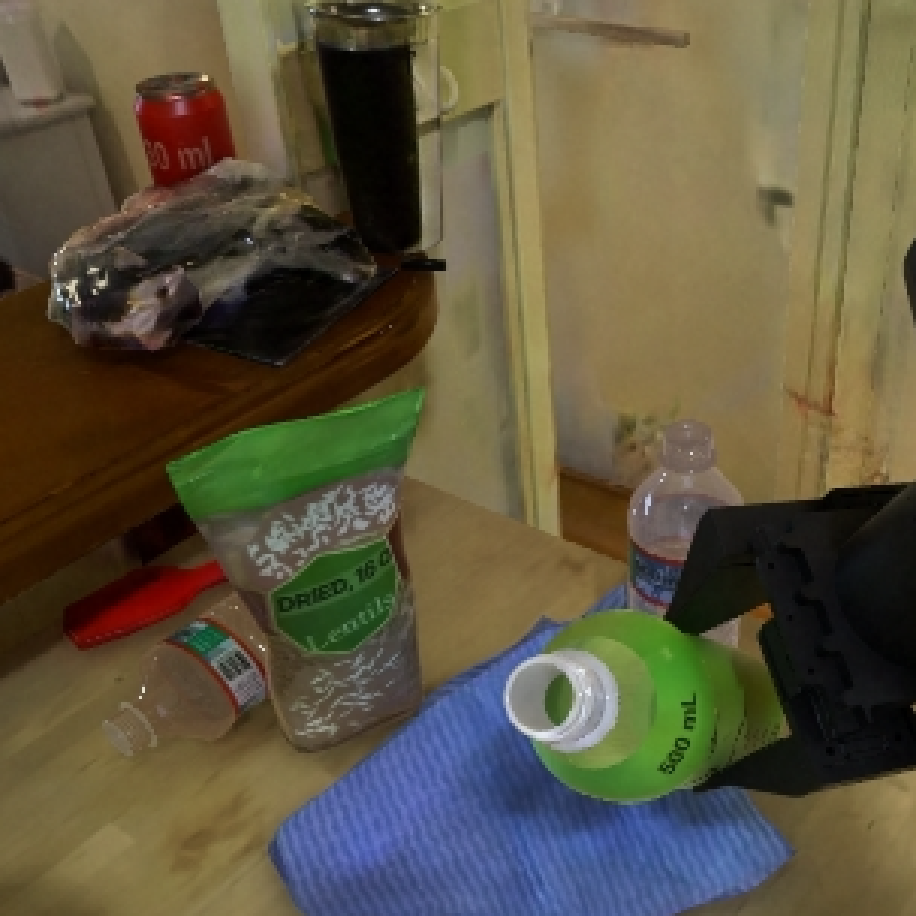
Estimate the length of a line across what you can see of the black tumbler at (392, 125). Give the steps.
Actual size ~ 8.1 cm
Edges: (331, 125), (442, 125)
Apparent size = 442 - 331 = 111 px
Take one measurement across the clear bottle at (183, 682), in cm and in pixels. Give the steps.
Actual size ~ 6.5 cm
Edges: (159, 645), (219, 736)
Apparent size = sqrt((219 - 159)**2 + (736 - 645)**2) = 109 px
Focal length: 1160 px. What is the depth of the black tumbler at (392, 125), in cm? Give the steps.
Depth = focal length * actual size / apparent size = 1160 * 8.1 / 111 = 84.6 cm
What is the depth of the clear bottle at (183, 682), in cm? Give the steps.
Depth = focal length * actual size / apparent size = 1160 * 6.5 / 109 = 69.2 cm
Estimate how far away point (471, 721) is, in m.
0.645
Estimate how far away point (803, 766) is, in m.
0.397
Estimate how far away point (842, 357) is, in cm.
199.0
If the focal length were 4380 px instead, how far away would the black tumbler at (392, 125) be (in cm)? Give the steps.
Depth = focal length * actual size / apparent size = 4380 * 8.1 / 111 = 319.6 cm
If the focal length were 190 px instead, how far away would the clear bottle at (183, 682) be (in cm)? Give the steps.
Depth = focal length * actual size / apparent size = 190 * 6.5 / 109 = 11.3 cm
